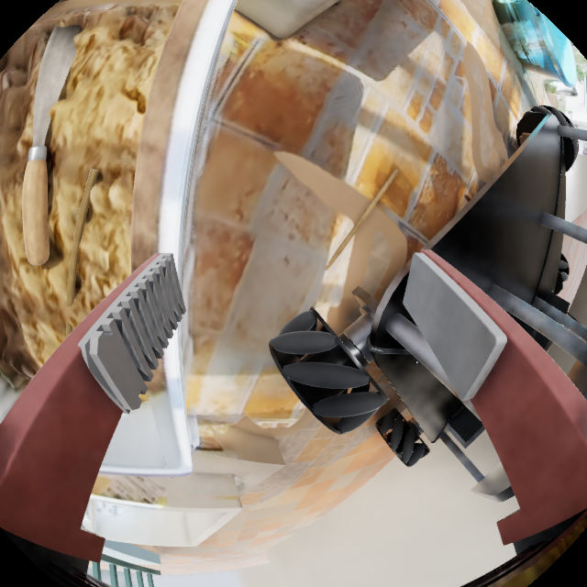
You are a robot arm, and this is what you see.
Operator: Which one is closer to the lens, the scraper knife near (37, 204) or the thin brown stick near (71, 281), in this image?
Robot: The scraper knife.
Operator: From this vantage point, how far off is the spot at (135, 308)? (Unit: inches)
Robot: About 1.9 inches.
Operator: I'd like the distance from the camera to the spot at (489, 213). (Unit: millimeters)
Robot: About 208 millimeters.
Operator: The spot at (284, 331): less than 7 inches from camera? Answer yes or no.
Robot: No.
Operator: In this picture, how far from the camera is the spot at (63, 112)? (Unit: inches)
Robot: About 3.6 inches.
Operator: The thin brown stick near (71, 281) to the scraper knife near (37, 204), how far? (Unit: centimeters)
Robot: About 6.4 centimeters.
